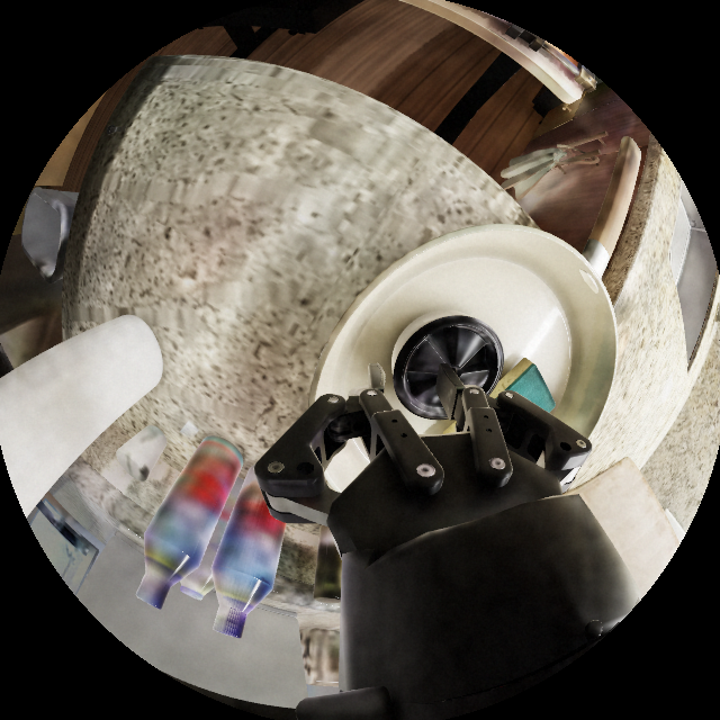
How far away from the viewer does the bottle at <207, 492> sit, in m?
0.181 m.
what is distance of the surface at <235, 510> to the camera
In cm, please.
19.7 cm.
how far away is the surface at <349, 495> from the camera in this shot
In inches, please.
2.7 in.
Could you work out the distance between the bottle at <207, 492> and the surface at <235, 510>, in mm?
35 mm.
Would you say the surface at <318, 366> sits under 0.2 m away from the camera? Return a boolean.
True
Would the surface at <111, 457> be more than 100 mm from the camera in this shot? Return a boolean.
True
